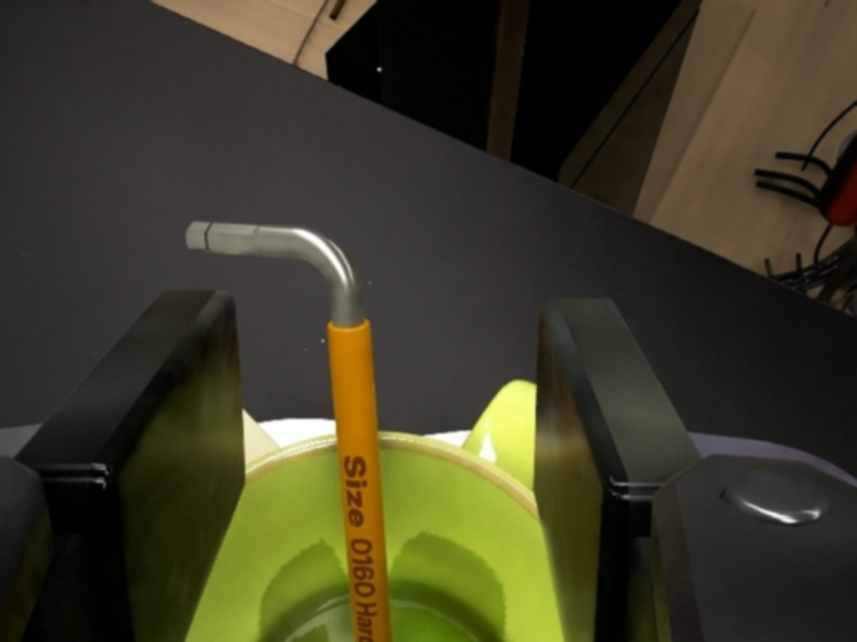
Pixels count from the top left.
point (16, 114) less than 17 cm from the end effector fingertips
Nope
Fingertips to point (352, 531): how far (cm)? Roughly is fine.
9 cm
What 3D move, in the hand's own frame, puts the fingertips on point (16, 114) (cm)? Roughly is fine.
Left 18 cm, down 2 cm, forward 36 cm
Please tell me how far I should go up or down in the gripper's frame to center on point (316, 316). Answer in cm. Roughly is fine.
Down 9 cm
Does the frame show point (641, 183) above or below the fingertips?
Above
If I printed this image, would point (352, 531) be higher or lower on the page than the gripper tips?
Lower
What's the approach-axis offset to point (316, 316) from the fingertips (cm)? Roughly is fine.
27 cm
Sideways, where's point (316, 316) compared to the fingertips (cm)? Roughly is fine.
Left 4 cm
